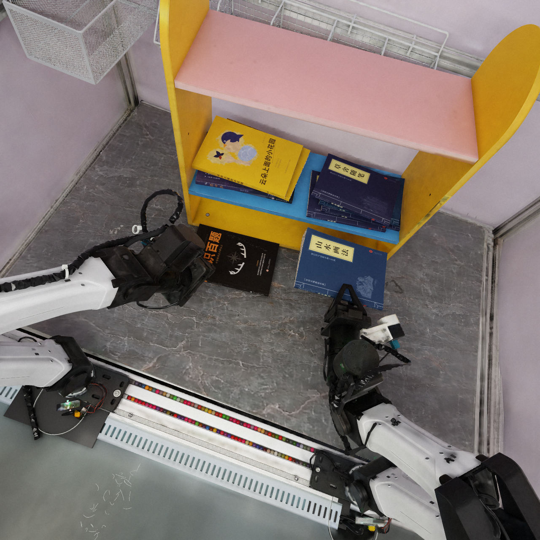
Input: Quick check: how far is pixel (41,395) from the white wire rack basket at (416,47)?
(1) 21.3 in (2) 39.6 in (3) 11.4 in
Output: (2)
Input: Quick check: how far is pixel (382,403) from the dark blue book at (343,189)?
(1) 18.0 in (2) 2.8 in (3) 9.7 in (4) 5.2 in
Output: (1)
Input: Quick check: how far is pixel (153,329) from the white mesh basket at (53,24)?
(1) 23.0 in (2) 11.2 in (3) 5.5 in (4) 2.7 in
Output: (1)
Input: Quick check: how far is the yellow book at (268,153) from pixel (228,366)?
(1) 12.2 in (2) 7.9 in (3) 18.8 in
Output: (3)
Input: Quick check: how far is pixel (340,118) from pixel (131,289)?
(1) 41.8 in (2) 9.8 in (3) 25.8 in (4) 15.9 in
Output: (4)
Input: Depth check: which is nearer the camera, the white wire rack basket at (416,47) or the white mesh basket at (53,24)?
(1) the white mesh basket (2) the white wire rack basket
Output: (1)
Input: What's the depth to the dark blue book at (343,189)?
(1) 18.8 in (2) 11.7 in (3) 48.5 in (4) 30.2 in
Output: (4)
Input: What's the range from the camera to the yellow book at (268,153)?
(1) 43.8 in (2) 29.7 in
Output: (2)
